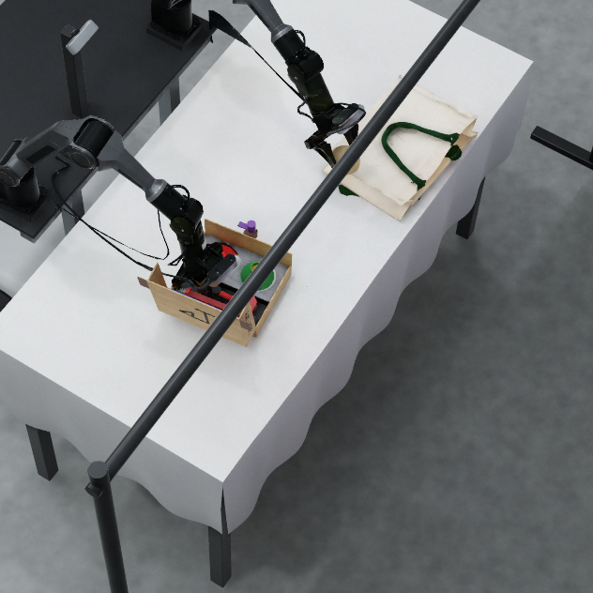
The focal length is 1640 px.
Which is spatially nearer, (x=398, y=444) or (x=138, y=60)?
(x=138, y=60)

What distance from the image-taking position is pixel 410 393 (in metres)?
4.423

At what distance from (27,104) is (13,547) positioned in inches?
44.58

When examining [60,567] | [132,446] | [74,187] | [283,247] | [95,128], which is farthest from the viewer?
[60,567]

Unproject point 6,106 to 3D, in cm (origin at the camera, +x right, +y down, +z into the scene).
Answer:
(-68.5, -44.8, 386.6)

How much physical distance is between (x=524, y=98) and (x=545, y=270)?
2.205 ft

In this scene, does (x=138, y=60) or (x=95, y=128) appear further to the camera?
(x=138, y=60)

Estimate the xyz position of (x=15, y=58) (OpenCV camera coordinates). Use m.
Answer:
(-0.676, -0.572, 3.943)

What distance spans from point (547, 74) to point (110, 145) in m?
2.036

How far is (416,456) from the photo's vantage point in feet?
14.186

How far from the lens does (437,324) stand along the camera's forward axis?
454.0 cm

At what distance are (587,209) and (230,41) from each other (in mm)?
1214

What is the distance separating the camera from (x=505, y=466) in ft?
14.157

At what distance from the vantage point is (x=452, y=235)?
4695 millimetres

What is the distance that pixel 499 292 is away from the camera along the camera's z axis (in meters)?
4.600

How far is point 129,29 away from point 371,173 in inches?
28.11

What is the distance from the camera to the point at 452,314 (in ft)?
14.950

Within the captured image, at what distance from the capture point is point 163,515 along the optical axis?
4.216m

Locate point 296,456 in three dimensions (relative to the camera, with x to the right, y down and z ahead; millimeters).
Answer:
(1, 422, 4315)

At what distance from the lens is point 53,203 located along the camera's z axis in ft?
11.871

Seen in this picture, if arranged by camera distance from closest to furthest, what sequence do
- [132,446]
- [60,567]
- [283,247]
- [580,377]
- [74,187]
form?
[132,446], [283,247], [74,187], [60,567], [580,377]

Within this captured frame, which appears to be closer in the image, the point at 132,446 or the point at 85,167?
the point at 132,446

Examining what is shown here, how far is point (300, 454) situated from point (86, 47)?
3.927ft
